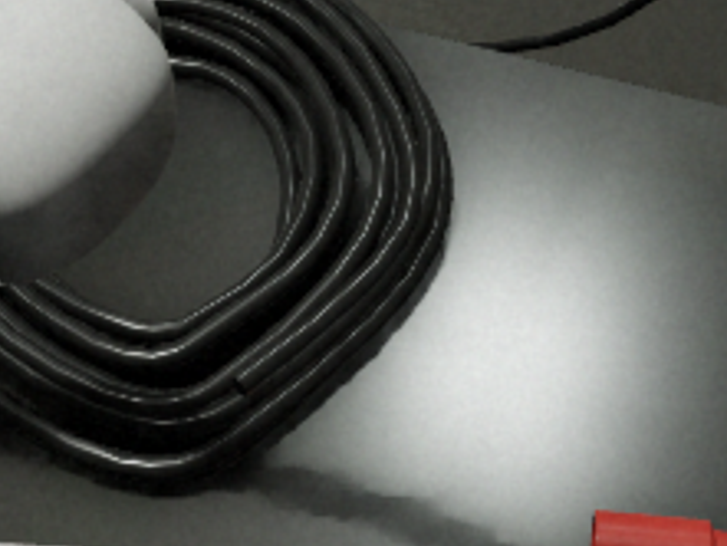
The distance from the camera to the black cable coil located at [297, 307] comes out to 41 cm.
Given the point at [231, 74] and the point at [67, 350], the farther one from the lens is the point at [231, 74].
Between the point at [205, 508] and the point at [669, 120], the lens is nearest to the point at [205, 508].
